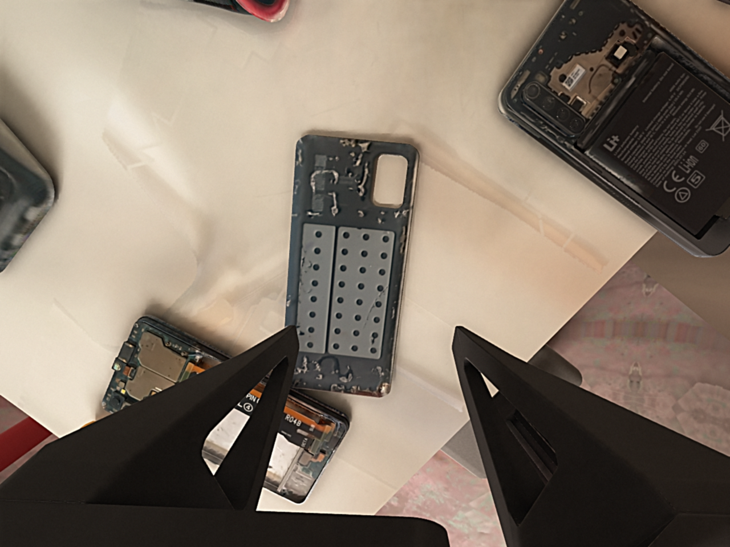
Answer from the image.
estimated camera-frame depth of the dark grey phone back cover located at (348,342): 152 millimeters
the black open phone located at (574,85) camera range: 124 millimeters
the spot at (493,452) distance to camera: 79 millimeters
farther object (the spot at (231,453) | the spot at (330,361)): The spot at (330,361)
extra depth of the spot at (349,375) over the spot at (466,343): 59 millimeters
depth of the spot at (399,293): 146 millimeters
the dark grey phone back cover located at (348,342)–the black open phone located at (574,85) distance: 191 millimeters
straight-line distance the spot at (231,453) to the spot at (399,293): 106 millimeters
